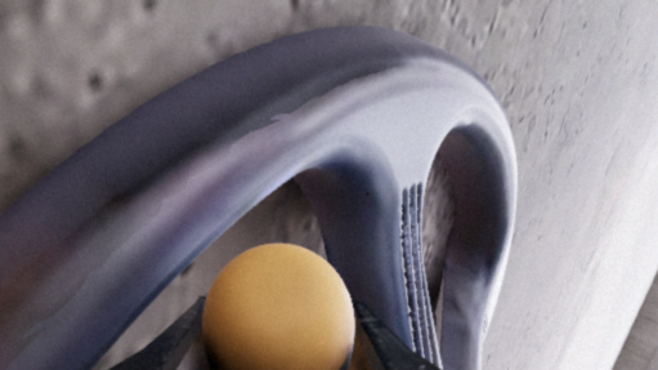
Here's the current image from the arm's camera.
(1) Estimate depth: the dark grey fan stand at 287,98.
Solution: 15.3 cm
(2) Estimate depth: pixel 478,107.
Solution: 24.4 cm
(3) Estimate depth: pixel 524,361.
Solution: 84.2 cm
(4) Estimate depth: pixel 197,241.
Solution: 13.3 cm
(5) Estimate depth: pixel 26,128.
Solution: 12.2 cm
